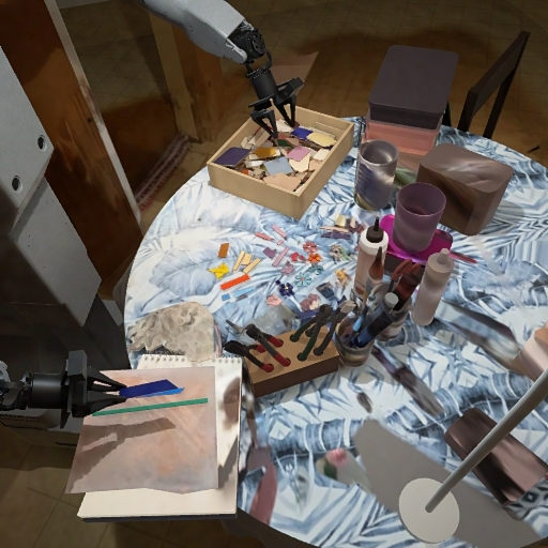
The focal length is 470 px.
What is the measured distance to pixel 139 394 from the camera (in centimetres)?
84.8

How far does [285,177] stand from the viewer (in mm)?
1247

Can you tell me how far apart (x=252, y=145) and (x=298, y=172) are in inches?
7.73

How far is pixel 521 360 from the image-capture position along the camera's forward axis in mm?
948

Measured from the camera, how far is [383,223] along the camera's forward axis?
1.127 meters

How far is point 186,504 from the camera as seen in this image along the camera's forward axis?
2.692ft

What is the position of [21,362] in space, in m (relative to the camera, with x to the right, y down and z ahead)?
(-0.766, 0.268, 1.442)

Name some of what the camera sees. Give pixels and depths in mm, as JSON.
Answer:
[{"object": "brown tub", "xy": [483, 181], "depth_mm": 1088}, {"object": "pointed blue tile", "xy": [124, 392], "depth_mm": 852}, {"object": "white spiral notebook", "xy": [146, 505], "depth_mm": 823}, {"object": "purple cup", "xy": [416, 219], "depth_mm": 976}, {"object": "pale pinkish sheet", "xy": [179, 441], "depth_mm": 884}, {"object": "beige cloth rag", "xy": [195, 328], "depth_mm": 1027}]

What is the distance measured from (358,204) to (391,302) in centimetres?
44.6

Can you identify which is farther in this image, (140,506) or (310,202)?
(310,202)

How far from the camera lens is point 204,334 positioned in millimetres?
1016

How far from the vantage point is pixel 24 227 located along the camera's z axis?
100.7cm

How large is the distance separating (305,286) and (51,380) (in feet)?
1.889

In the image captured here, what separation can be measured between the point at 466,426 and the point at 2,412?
1.312m

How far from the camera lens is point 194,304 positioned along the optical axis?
1.080 m

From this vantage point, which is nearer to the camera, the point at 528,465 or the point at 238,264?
the point at 528,465

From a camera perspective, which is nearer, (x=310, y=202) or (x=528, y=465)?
(x=528, y=465)

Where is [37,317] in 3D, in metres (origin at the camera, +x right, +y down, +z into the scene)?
(-0.623, 0.115, 1.254)
